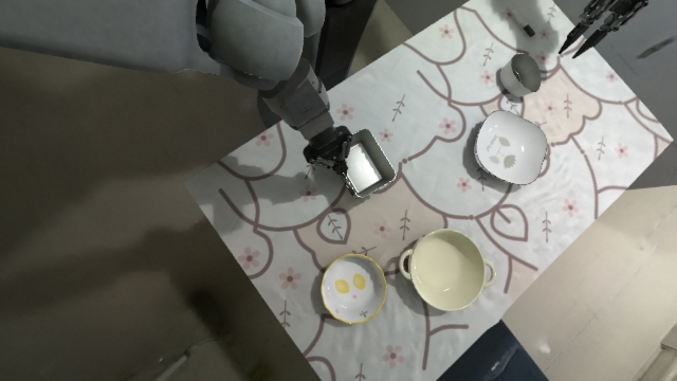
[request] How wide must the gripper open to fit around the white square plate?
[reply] approx. 0.182 m
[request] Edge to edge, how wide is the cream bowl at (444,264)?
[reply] approx. 0.174 m
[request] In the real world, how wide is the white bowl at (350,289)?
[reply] approx. 0.144 m
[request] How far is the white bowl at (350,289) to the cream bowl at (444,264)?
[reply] approx. 0.238 m
